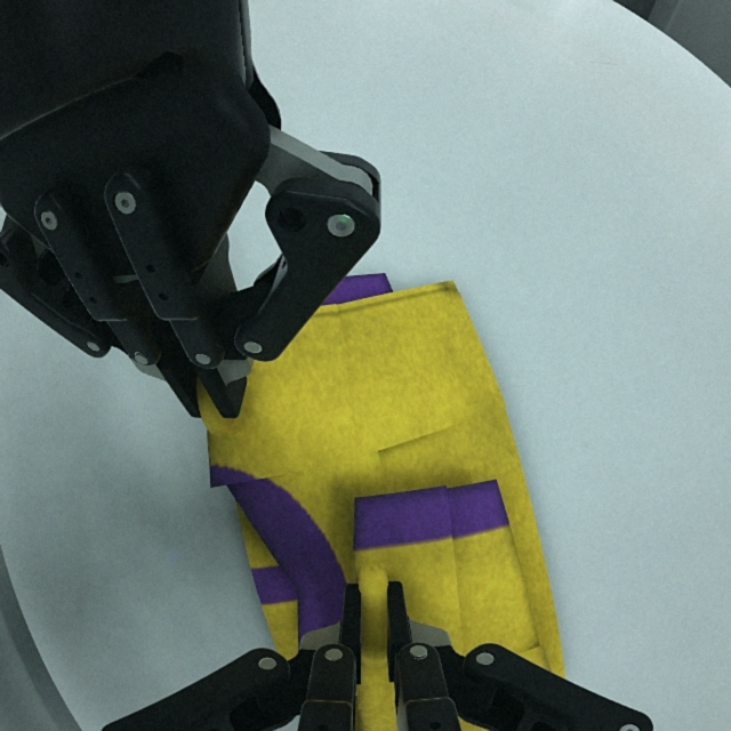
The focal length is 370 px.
ok so point (x=481, y=244) and point (x=564, y=418), which one is further away from the camera in this shot -> point (x=481, y=244)
How far is point (x=388, y=360) from where the picture was taken? -> around 0.185m
How do point (x=326, y=612) and point (x=99, y=339) compare, which is closer to the camera? -> point (x=99, y=339)
